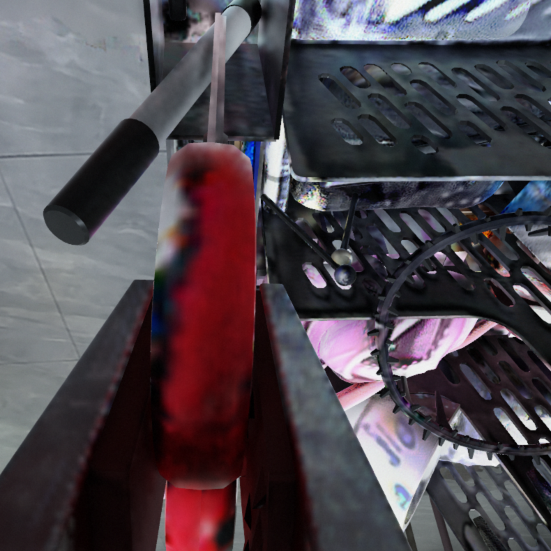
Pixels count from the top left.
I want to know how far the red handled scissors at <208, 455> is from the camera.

approx. 4.6 cm

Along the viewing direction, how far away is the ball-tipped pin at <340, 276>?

approx. 22.8 cm

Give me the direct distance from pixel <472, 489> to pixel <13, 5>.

approx. 102.2 cm

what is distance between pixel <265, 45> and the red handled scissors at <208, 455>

approx. 20.6 cm

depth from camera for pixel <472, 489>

approx. 36.3 cm

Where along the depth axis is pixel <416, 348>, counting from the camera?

approx. 26.7 cm

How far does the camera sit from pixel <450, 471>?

approx. 37.1 cm

